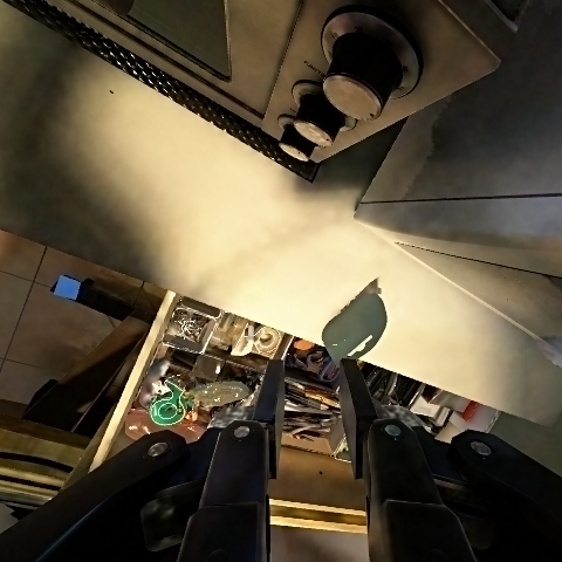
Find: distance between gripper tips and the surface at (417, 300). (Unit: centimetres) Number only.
34.2

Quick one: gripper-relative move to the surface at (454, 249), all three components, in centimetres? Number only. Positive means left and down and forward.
[-10.5, -4.8, 9.2]

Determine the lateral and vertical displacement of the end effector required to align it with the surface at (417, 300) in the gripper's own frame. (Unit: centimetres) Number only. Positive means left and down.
[-16.8, 4.6]

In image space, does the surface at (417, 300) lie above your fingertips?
yes

